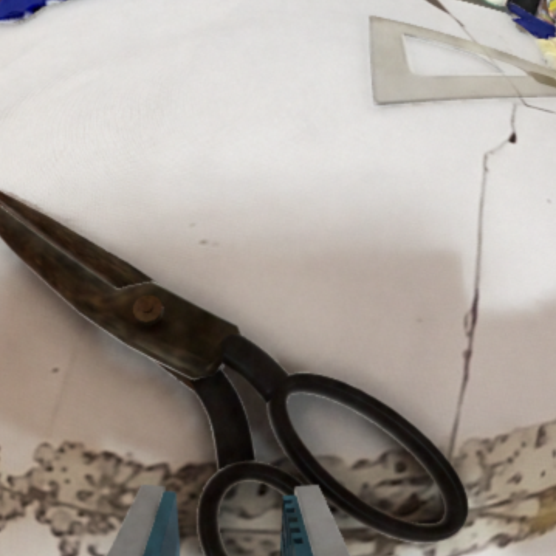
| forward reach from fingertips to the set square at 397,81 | 6.5 in |
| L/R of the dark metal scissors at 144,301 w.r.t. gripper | left |
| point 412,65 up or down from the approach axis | up |
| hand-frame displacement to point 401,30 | 6.3 in right, 11.3 in up and 8.7 in forward |
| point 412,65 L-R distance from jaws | 5.6 in right |
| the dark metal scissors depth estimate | 5.7 in |
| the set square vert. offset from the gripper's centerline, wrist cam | 7.9 in up |
